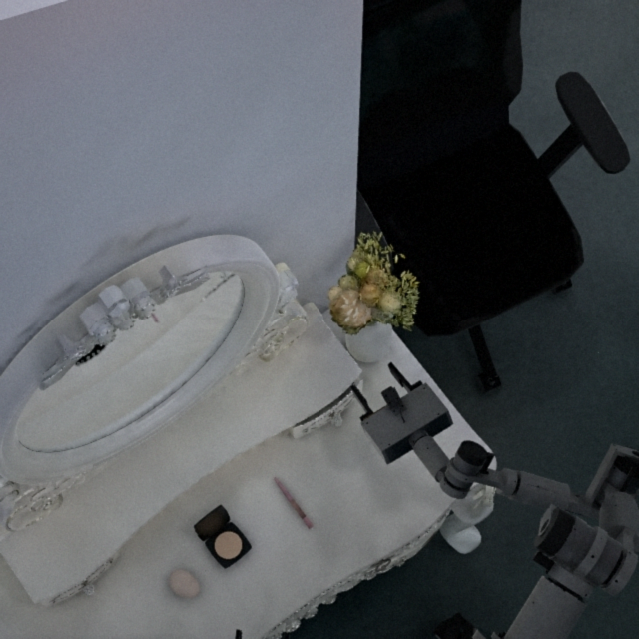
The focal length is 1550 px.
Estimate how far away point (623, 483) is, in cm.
267.9
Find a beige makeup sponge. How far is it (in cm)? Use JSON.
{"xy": [188, 581], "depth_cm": 286.2}
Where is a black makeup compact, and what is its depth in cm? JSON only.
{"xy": [221, 537], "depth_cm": 291.0}
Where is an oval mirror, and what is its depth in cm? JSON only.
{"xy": [213, 324], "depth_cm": 264.0}
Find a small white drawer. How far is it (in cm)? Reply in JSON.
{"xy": [325, 413], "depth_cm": 292.5}
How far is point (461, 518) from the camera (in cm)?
309.8
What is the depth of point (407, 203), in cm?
345.7
